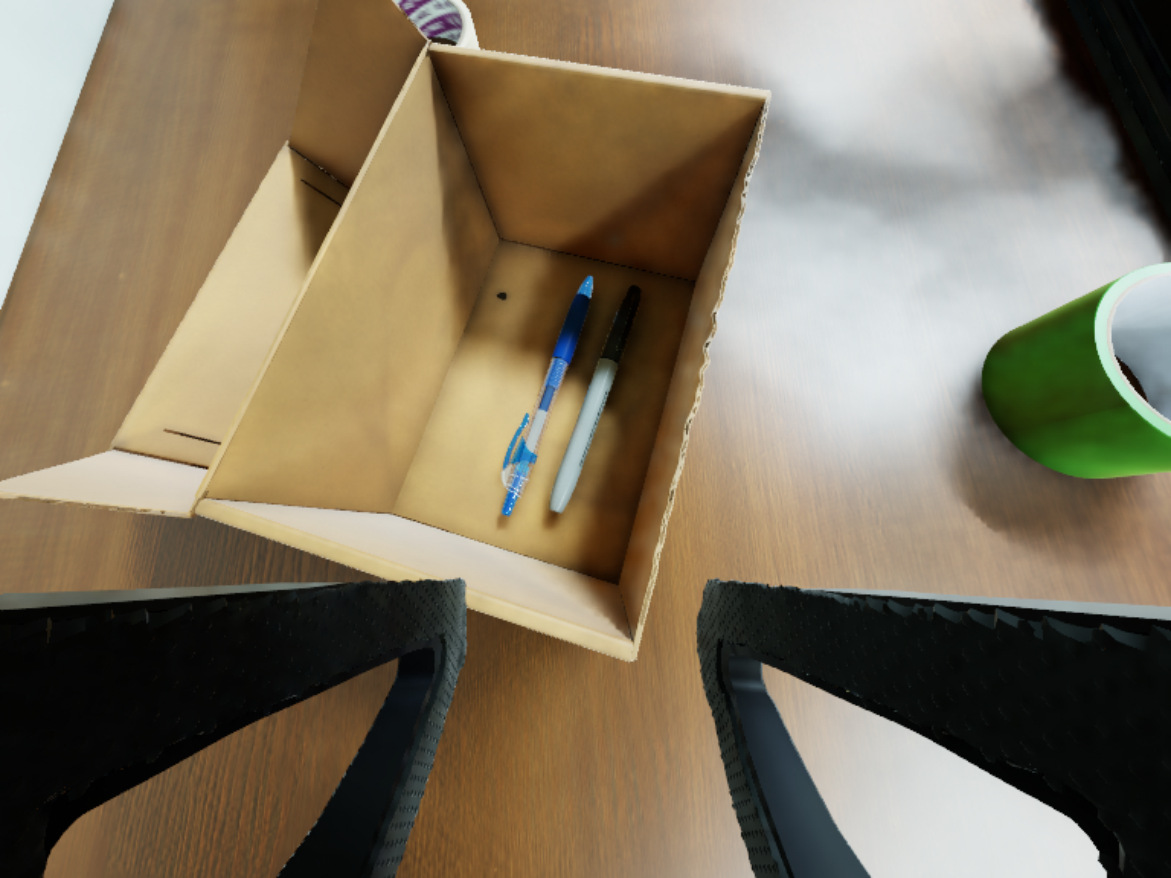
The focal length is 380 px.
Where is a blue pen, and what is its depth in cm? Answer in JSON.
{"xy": [520, 468], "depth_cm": 19.5}
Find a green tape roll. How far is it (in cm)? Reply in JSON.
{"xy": [1100, 429], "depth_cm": 16.5}
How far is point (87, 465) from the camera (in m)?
0.139
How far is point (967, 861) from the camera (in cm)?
16.1
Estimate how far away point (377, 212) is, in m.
0.145
